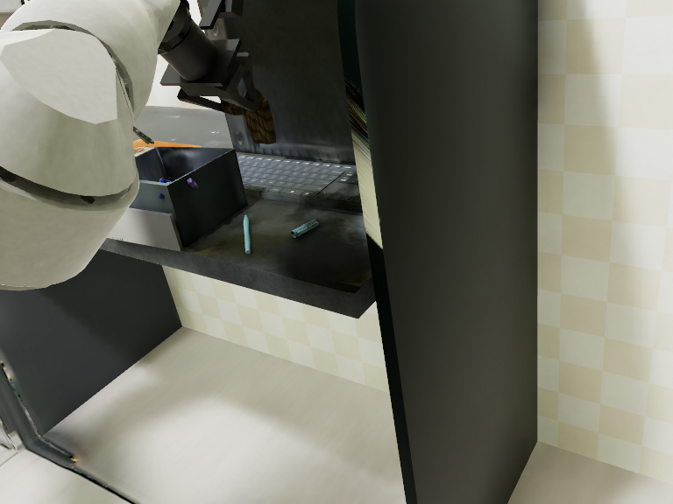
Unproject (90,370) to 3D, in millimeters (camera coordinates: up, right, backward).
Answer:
(-384, -795, -2035)

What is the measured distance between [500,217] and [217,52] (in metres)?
0.59

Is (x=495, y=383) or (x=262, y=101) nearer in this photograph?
(x=262, y=101)

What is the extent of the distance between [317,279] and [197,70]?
30.2 cm

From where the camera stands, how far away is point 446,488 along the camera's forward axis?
3.649 ft

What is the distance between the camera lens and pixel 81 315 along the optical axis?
197.2cm

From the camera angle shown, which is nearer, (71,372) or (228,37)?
(228,37)

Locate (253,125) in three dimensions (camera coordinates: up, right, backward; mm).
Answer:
(181, -118, -900)

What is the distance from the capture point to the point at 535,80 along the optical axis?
1160 mm

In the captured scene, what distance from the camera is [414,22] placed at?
76.0 centimetres

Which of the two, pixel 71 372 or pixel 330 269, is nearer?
pixel 330 269

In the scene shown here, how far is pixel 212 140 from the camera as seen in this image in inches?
56.57

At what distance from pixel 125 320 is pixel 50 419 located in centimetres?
37.9

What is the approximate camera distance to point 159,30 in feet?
1.83

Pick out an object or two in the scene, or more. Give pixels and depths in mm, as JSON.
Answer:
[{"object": "box", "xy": [174, 233], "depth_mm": 948}]

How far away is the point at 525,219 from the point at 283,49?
0.57 meters

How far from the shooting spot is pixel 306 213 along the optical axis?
1.01 meters

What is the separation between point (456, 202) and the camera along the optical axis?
94.8cm
